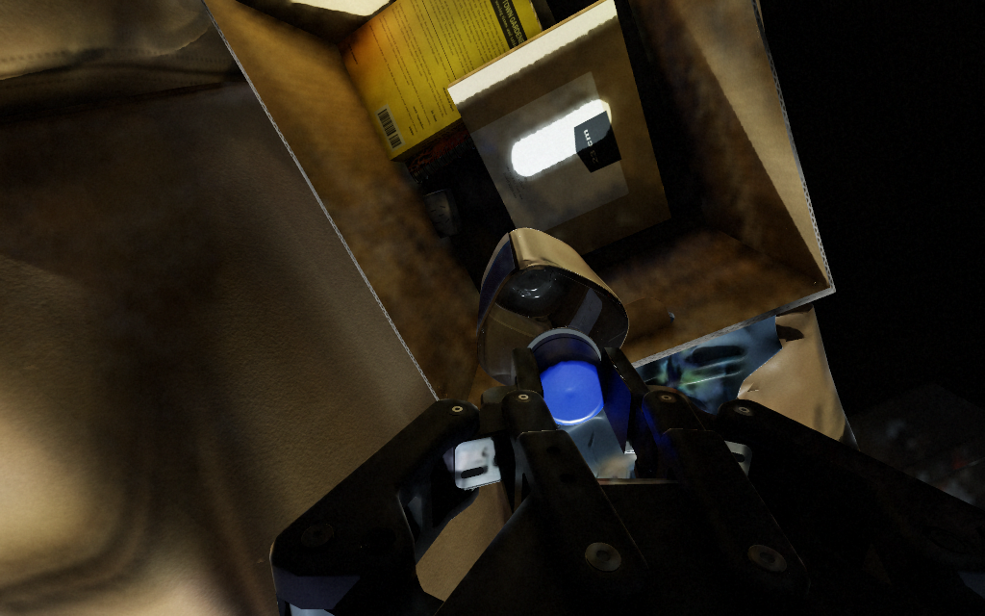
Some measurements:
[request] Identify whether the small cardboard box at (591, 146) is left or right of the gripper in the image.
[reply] Right
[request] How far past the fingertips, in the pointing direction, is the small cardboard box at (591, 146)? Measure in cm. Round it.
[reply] 32 centimeters
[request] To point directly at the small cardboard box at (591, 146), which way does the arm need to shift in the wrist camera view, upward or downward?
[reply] Up
